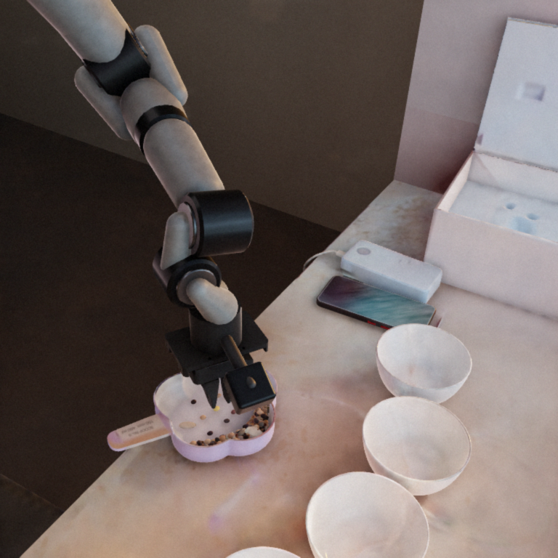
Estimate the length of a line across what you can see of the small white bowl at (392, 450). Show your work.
Physical span ≈ 11.8 cm
Edge pixels: (366, 415), (462, 470)
Apparent span = sqrt((462 - 366)^2 + (470 - 415)^2) = 111 px
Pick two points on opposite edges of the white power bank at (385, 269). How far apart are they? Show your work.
Physical span ≈ 15.1 cm
Edge pixels: (344, 254), (437, 288)
Apparent span = sqrt((437 - 344)^2 + (288 - 254)^2) = 99 px
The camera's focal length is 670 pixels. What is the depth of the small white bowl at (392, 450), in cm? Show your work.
Depth = focal length * physical span / apparent span = 670 * 11.8 / 111 = 71.2 cm
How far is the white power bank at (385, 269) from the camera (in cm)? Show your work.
Depth = focal length * physical span / apparent span = 670 * 15.1 / 99 = 102.2 cm
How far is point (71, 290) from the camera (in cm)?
216.4
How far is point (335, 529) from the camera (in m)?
0.687
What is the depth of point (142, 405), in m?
1.786
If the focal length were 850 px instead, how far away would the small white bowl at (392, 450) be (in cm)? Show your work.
Depth = focal length * physical span / apparent span = 850 * 11.8 / 111 = 90.4 cm
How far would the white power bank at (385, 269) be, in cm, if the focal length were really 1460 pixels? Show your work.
Depth = focal length * physical span / apparent span = 1460 * 15.1 / 99 = 222.7 cm
